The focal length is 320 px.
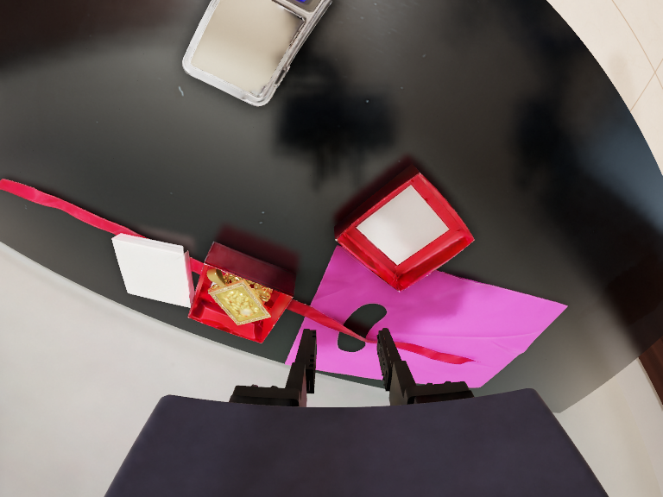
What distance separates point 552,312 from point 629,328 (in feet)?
0.859

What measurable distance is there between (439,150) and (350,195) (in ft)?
0.239

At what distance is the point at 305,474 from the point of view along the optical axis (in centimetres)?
7.3

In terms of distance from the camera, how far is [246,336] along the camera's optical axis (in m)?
0.294

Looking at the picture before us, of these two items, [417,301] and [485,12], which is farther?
[417,301]

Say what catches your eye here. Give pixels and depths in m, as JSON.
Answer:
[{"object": "red ribbon", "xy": [22, 191], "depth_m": 0.212}, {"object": "red box lid", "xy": [373, 232], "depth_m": 0.252}, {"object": "gold pendant", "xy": [234, 292], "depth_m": 0.266}, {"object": "white square box", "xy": [139, 259], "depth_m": 0.254}]

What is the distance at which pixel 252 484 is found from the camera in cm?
6.8

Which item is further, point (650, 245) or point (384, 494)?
point (650, 245)

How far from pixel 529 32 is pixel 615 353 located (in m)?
0.611

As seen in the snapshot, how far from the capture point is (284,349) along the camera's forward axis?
353 millimetres

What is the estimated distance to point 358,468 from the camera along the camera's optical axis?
2.95 inches

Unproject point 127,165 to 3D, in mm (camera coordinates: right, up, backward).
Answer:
(-159, 65, -210)

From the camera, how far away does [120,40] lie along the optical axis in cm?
15.2

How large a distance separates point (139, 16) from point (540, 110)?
286 mm

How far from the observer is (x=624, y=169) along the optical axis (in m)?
0.209

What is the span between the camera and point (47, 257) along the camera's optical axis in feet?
0.874

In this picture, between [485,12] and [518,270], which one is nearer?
[485,12]

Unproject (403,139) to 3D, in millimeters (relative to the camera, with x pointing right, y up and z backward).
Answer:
(49, 74, -206)
